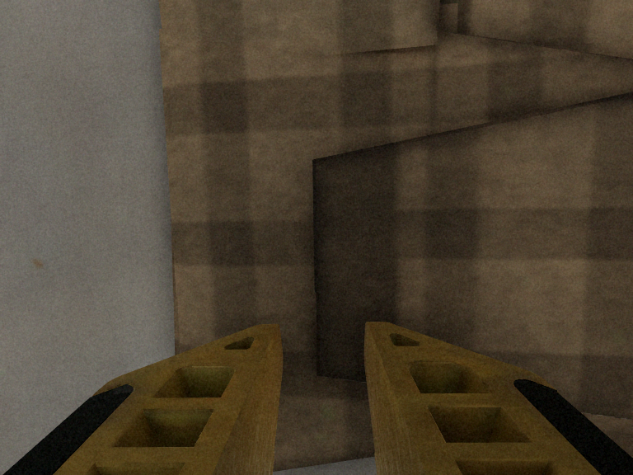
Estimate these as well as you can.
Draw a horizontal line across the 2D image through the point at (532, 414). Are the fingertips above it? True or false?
True
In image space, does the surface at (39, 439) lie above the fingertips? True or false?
False
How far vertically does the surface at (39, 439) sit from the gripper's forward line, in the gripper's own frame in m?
0.067 down
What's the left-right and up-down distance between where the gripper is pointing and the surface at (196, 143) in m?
0.038 left, 0.036 up
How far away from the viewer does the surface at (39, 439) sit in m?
0.139
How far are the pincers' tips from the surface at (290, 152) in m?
0.053
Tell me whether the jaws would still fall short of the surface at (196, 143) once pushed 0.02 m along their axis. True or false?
True
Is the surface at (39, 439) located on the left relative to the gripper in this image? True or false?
True
